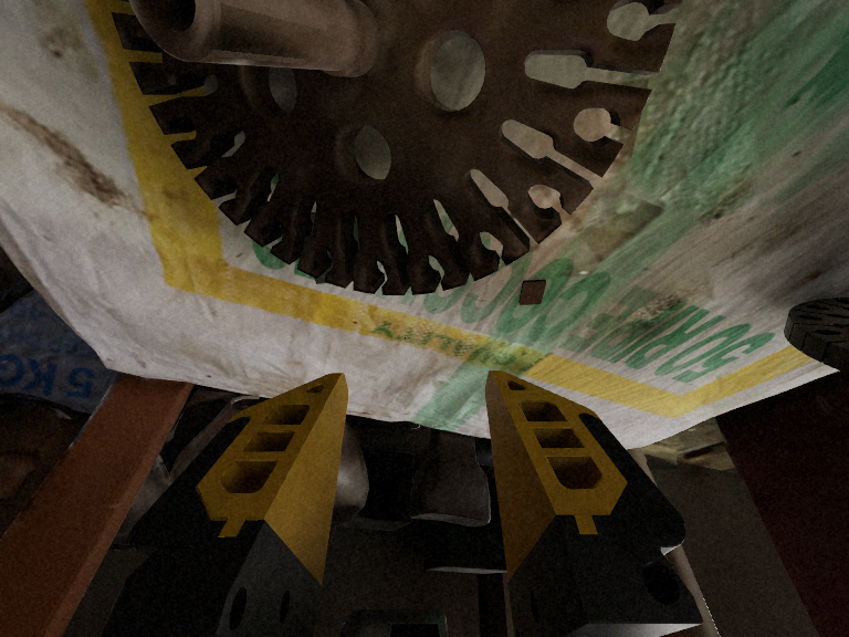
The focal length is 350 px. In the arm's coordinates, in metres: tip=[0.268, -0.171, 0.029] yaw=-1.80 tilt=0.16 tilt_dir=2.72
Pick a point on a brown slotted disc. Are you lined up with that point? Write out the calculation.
Brown slotted disc: pixel (331, 40)
Spot straight below the gripper: (426, 212)
Error right in the picture ≈ -0.020 m
Error up in the picture ≈ 0.096 m
Picture right, in the arm's axes = (cos(yaw), sin(yaw)) = (cos(-1.80), sin(-1.80)) = (-0.227, -0.974)
Picture up, in the arm's axes = (-sin(yaw), cos(yaw)) = (0.974, -0.227)
Move = error right × picture right + error up × picture up = -0.020 × (-0.227, -0.974) + 0.096 × (0.974, -0.227) = (0.098, -0.002) m
Target = tip + move = (0.268, -0.171) + (0.098, -0.002) = (0.366, -0.173) m
Length of the move = √(0.098² + (-0.002)²) = 0.098 m
Lined up (within 0.02 m)? 0.098 ≥ 0.02, so no
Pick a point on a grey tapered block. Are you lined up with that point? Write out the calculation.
Grey tapered block: pixel (457, 479)
Spot straight below the gripper: (426, 212)
Error right in the picture ≈ 0.044 m
Error up in the picture ≈ -0.369 m
Picture right, in the arm's axes = (cos(yaw), sin(yaw)) = (cos(-1.80), sin(-1.80)) = (-0.227, -0.974)
Picture up, in the arm's axes = (-sin(yaw), cos(yaw)) = (0.974, -0.227)
Move = error right × picture right + error up × picture up = 0.044 × (-0.227, -0.974) + (-0.369) × (0.974, -0.227) = (-0.369, 0.041) m
Target = tip + move = (0.268, -0.171) + (-0.369, 0.041) = (-0.101, -0.130) m
Length of the move = √((-0.369)² + 0.041²) = 0.371 m
Lined up (within 0.02 m)? 0.371 ≥ 0.02, so no
